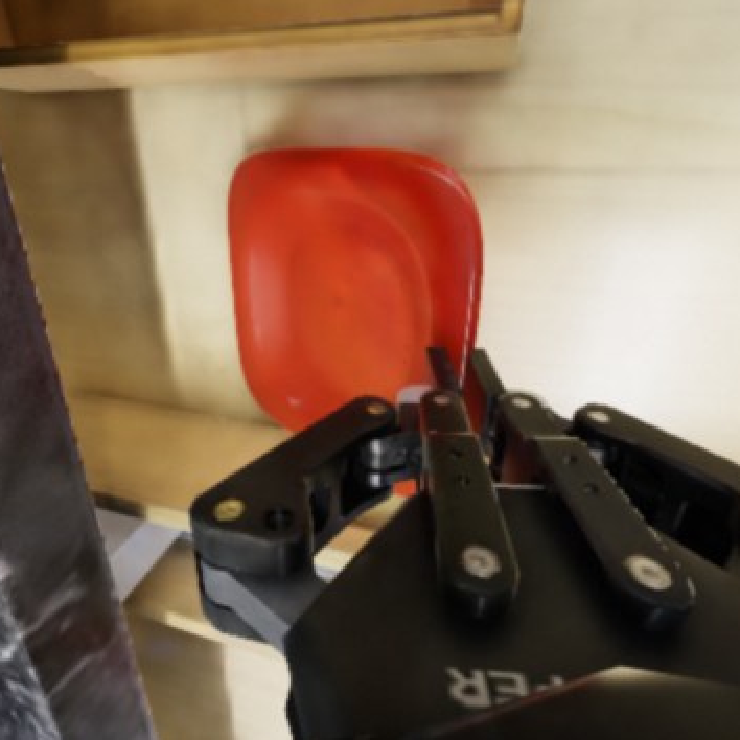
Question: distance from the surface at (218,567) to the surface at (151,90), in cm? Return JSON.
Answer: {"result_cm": 24}

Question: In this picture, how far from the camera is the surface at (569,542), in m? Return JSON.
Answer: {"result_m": 0.09}

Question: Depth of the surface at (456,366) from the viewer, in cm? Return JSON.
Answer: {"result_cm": 16}

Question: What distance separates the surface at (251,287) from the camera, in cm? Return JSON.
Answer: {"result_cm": 24}

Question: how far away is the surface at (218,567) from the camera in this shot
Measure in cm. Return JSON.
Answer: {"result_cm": 9}

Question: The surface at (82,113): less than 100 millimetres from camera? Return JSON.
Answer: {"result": false}

